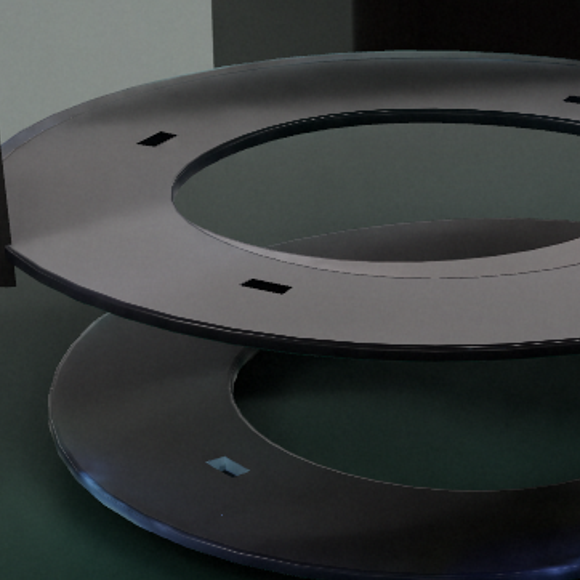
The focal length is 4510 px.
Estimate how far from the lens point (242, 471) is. 0.503m
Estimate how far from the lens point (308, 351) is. 0.445m
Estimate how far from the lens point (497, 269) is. 0.471m
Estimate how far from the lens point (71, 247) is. 0.472m
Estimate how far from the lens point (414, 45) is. 1.126m
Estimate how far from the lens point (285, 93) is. 0.522m
